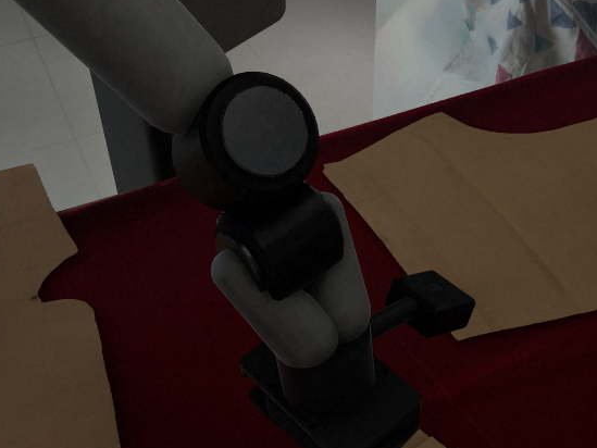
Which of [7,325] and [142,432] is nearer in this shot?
[142,432]

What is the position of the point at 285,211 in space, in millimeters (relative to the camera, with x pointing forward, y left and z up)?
(468, 7, 7)

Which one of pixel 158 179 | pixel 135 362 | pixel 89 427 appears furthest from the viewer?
pixel 158 179

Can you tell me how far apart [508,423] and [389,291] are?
18.4cm

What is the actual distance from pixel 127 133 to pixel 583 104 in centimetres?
55.2

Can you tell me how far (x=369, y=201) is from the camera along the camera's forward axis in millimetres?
871

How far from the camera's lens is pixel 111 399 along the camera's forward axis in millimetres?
703

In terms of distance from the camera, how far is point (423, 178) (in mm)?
893

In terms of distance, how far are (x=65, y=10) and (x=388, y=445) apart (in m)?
0.306

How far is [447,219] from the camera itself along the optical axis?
84.7 centimetres

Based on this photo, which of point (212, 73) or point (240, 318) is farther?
point (240, 318)

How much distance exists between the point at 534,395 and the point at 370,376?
233mm

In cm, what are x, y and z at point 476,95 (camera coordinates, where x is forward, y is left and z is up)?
(101.0, -20.3, 14.7)

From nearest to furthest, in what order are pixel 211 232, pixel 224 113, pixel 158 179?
pixel 224 113, pixel 211 232, pixel 158 179

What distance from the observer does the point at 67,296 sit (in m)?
0.798

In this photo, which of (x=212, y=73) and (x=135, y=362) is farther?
(x=135, y=362)

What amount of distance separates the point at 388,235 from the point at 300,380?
354 mm

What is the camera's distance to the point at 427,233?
32.79 inches

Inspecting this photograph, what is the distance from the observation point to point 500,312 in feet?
2.485

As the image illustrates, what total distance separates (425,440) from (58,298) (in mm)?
351

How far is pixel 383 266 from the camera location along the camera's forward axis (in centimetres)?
81.0

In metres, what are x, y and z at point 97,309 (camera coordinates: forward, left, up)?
(0.785, 0.177, -0.075)

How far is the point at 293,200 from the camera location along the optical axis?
47.3cm
